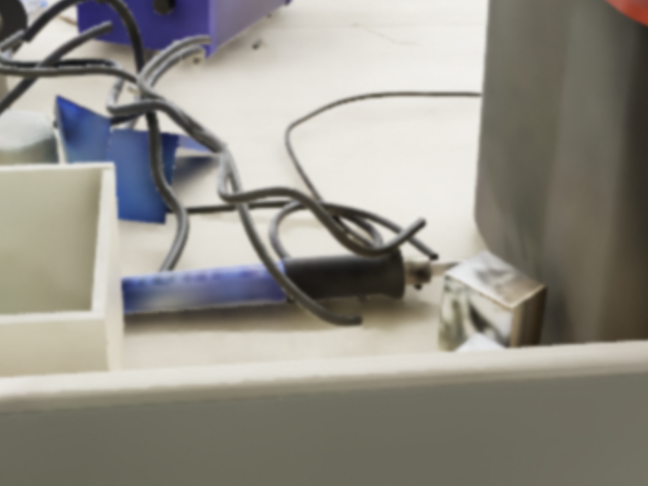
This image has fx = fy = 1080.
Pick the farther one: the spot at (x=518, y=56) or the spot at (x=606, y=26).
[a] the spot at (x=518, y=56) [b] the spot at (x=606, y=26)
a
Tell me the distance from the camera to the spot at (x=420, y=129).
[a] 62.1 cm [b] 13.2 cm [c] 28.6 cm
a
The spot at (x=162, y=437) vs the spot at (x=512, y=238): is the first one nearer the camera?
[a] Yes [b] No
a
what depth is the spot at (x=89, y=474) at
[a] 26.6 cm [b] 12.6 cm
a
